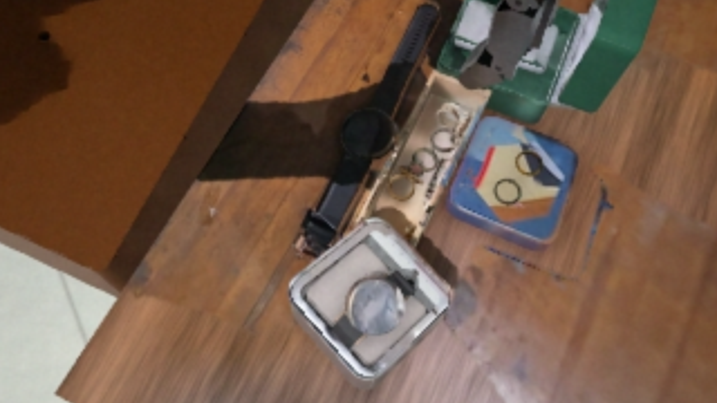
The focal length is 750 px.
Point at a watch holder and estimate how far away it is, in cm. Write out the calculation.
Location: (334, 292)
Opposite edges: (316, 310), (376, 255)
Span in pixels = sqrt((376 - 316)^2 + (310 - 255)^2) = 81 px
True span: about 5.8 cm
Depth = focal length * true span / span in pixels = 750 * 5.8 / 81 = 53.7 cm
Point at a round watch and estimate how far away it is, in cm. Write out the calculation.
Location: (382, 296)
Opposite edges: (339, 340), (403, 276)
Span in pixels = sqrt((403 - 339)^2 + (340 - 276)^2) = 91 px
True span: about 6.4 cm
Depth = focal length * true span / span in pixels = 750 * 6.4 / 91 = 52.7 cm
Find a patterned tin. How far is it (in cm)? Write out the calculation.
Location: (469, 195)
Opposite edges: (461, 159), (566, 204)
Span in pixels = sqrt((566 - 461)^2 + (204 - 159)^2) = 114 px
True span: about 8.9 cm
Depth = focal length * true span / span in pixels = 750 * 8.9 / 114 = 58.6 cm
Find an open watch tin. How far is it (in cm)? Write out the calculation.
Location: (413, 272)
Opposite edges: (319, 346), (418, 253)
Span in pixels = sqrt((418 - 319)^2 + (346 - 253)^2) = 136 px
True span: about 9.6 cm
Depth = focal length * true span / span in pixels = 750 * 9.6 / 136 = 52.9 cm
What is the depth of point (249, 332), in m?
0.576
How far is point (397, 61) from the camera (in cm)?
66.4
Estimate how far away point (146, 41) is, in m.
0.788
